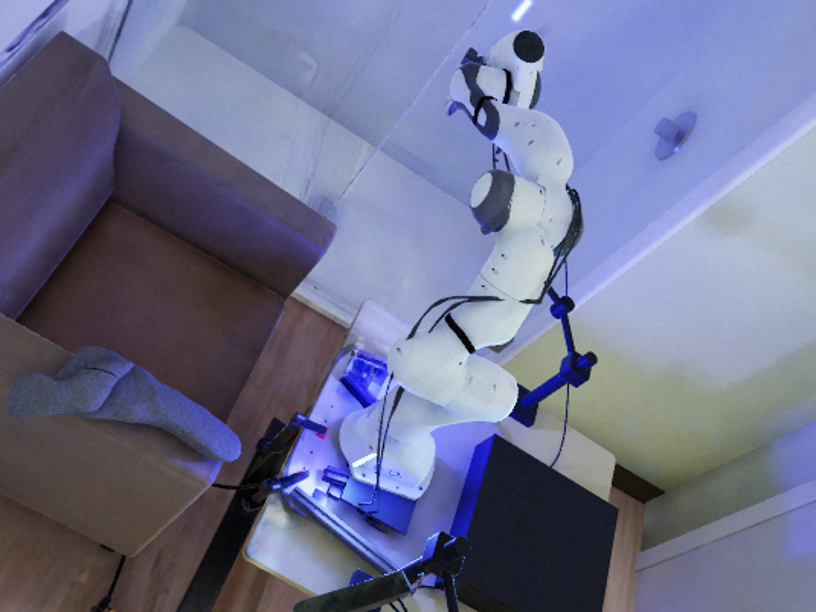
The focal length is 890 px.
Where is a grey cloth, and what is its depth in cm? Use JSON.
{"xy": [78, 391], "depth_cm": 161.4}
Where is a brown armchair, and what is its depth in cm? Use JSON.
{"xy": [32, 212], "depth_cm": 176.7}
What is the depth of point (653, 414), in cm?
291.7
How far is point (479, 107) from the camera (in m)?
1.750
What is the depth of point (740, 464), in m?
2.939
